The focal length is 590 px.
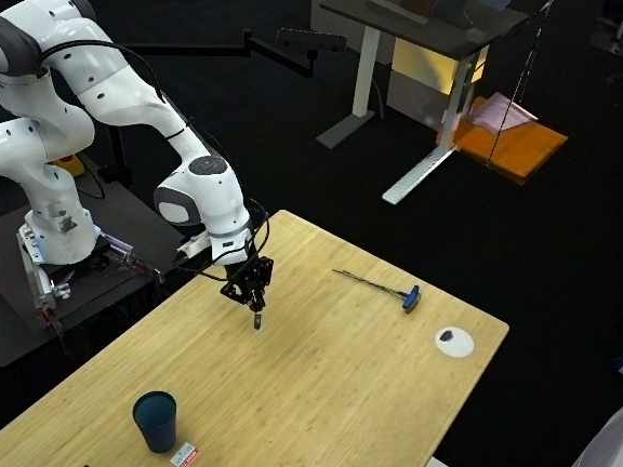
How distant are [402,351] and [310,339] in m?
0.229

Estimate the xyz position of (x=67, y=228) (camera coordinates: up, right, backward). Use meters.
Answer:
(0.012, -0.603, -1.454)

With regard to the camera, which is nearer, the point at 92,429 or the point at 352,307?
the point at 92,429

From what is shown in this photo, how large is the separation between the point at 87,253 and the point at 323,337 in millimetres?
651

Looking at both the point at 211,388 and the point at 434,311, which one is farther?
the point at 434,311

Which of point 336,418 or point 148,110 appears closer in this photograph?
point 148,110

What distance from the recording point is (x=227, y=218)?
110.8cm

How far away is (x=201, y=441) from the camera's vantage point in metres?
1.256

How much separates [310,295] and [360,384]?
11.76 inches

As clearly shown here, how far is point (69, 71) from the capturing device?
101.2 centimetres

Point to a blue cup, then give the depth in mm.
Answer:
[159, 404], 1227 mm

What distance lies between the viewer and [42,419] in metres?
1.275

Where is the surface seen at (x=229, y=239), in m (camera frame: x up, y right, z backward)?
(-0.011, -0.156, -1.124)

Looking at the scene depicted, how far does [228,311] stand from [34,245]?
52.2 cm

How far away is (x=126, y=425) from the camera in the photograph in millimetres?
1275

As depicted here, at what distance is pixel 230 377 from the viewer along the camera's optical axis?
4.524ft

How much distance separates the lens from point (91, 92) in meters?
1.021

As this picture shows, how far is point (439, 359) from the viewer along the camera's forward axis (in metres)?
1.448
